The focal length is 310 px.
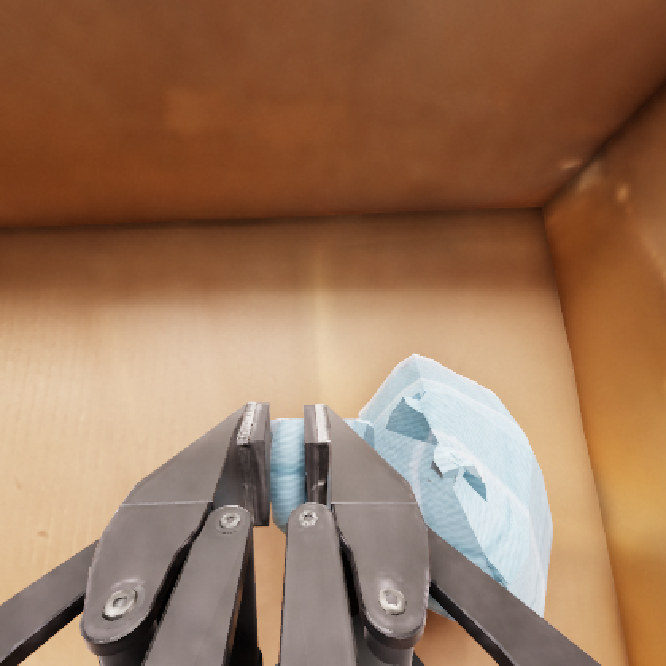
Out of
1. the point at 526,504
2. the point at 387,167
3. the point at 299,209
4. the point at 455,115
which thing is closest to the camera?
the point at 526,504

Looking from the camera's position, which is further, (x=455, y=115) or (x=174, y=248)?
(x=174, y=248)

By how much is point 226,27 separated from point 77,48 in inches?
1.79

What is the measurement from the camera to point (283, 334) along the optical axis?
15.4 cm

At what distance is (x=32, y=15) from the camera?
0.086 meters

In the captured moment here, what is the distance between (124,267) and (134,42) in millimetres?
98

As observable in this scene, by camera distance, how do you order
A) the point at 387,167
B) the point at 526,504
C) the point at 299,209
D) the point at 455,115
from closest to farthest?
1. the point at 526,504
2. the point at 455,115
3. the point at 387,167
4. the point at 299,209

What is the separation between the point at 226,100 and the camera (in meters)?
0.113

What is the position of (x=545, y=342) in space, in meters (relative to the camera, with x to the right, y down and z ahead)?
(0.100, 0.006, 0.159)

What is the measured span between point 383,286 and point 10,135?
0.539 ft

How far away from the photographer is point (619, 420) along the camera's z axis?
5.24 inches

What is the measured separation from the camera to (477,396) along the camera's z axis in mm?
104

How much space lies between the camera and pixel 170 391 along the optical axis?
14.2 centimetres

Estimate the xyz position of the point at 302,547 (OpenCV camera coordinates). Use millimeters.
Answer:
(-4, 29, 39)

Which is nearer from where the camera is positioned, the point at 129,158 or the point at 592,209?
the point at 129,158

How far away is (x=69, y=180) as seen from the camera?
0.138m

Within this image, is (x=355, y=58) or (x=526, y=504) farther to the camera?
(x=355, y=58)

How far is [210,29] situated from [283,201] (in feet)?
0.232

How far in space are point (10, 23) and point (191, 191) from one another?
2.73 inches

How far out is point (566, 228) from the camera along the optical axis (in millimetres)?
165

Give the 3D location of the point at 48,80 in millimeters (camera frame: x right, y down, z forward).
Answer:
(-92, -81, 101)

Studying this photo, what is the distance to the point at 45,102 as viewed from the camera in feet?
0.351

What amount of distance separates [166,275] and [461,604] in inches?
6.83
